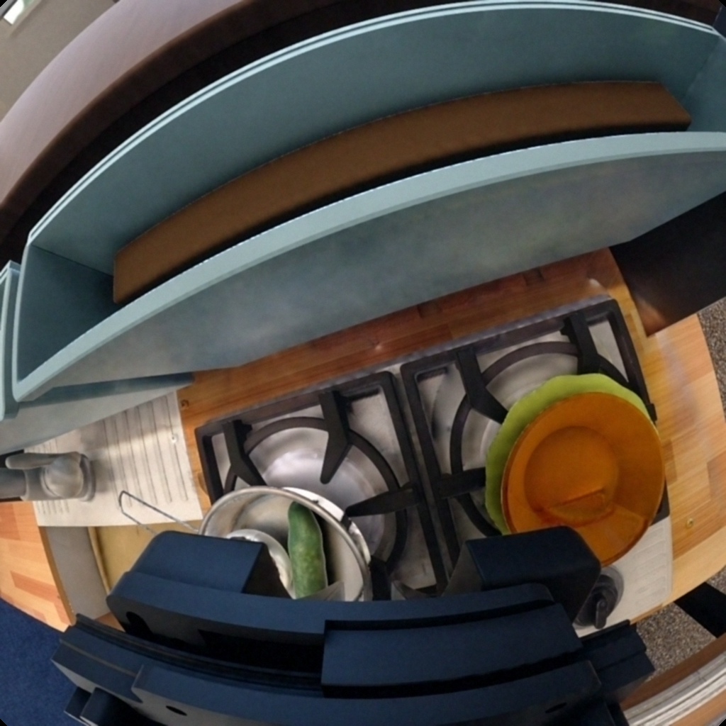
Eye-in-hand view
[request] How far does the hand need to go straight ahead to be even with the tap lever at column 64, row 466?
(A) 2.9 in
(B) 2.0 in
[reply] A
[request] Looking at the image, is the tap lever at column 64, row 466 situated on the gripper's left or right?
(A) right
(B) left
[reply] B
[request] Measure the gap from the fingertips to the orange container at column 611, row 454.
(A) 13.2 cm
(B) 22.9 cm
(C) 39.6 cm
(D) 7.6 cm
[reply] A
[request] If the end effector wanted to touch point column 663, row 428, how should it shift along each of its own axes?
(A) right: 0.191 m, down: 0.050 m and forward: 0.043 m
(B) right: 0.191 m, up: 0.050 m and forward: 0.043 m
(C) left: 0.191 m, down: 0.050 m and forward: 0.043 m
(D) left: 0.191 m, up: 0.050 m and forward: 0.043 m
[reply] B
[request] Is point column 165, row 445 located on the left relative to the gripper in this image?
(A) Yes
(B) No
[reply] A
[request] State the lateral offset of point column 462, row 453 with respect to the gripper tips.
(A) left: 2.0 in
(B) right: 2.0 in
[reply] B
